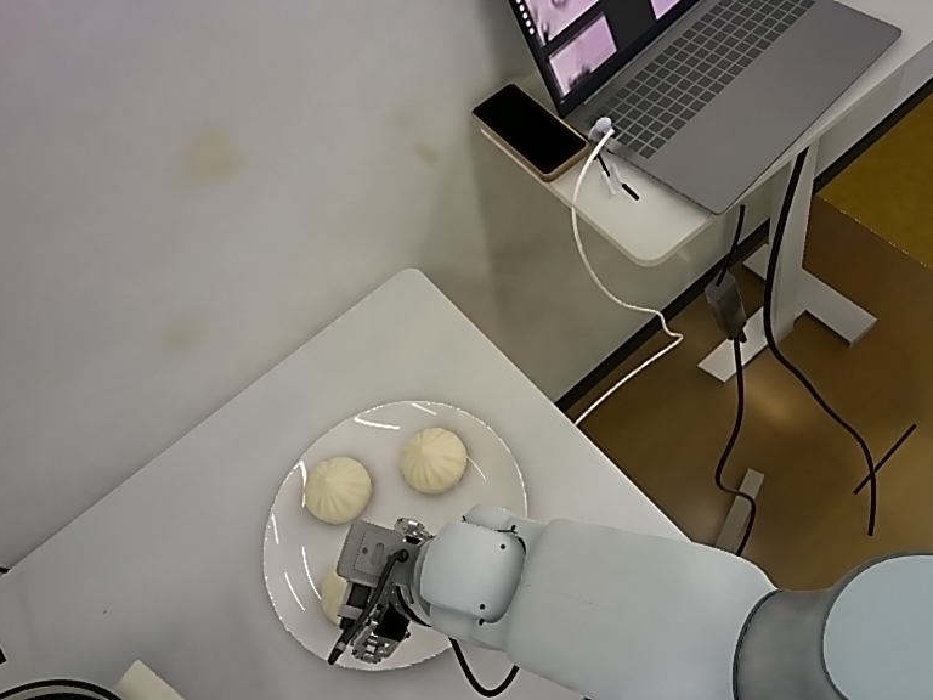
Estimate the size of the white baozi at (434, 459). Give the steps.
Actual size ≈ 7.6 cm
Edge pixels: (410, 484), (457, 437)
Size in pixels = sqrt((457 - 410)^2 + (484 - 437)^2) = 66 px
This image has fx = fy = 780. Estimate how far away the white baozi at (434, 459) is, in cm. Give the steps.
Distance from the camera = focal length * actual size / size in pixels = 780 * 7.6 / 66 = 89.8 cm
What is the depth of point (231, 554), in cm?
93.9
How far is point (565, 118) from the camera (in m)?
0.978
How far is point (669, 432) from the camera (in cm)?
172.7
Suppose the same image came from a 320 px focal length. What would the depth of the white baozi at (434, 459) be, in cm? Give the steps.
Distance from the camera = focal length * actual size / size in pixels = 320 * 7.6 / 66 = 36.8 cm
